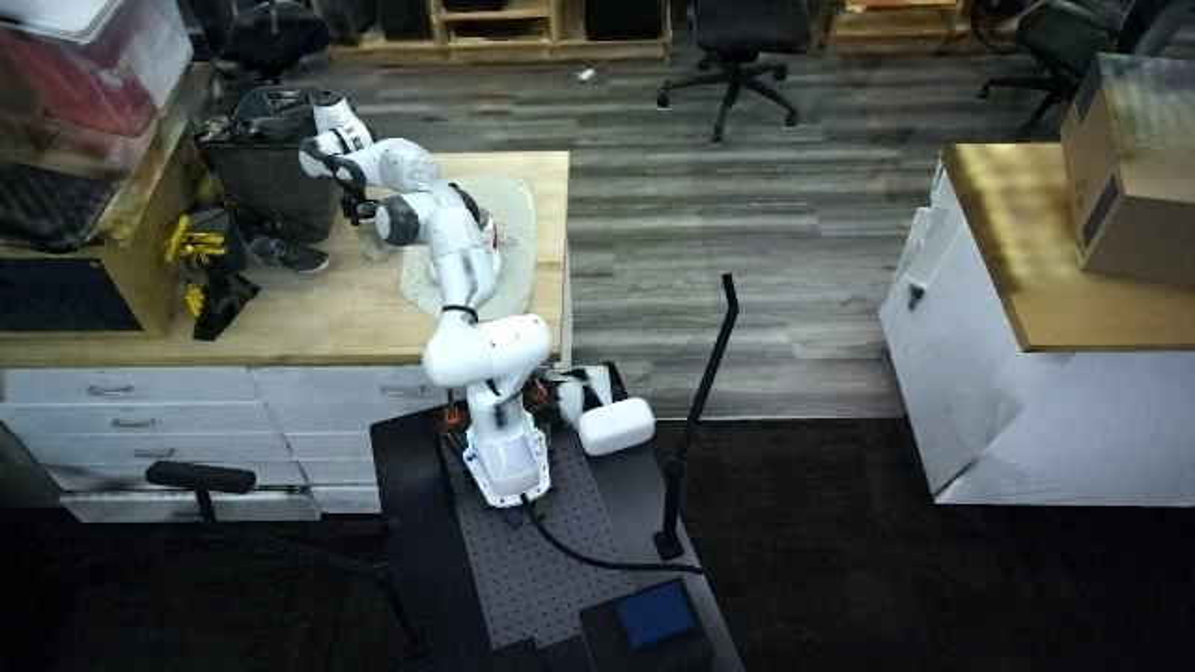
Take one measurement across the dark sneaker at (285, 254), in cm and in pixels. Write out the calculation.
Physical size: about 21.2 cm
Endpoints: (252, 245), (328, 266)
Size in pixels = sqrt((328 - 252)^2 + (266 - 245)^2) = 79 px
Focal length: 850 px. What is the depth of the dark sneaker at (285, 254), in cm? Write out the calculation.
Distance = focal length * physical size / size in pixels = 850 * 21.2 / 79 = 228.1 cm
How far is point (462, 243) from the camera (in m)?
1.625
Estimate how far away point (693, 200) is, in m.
3.775
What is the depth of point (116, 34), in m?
2.051
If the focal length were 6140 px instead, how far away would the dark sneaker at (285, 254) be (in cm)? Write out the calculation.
Distance = focal length * physical size / size in pixels = 6140 * 21.2 / 79 = 1647.7 cm
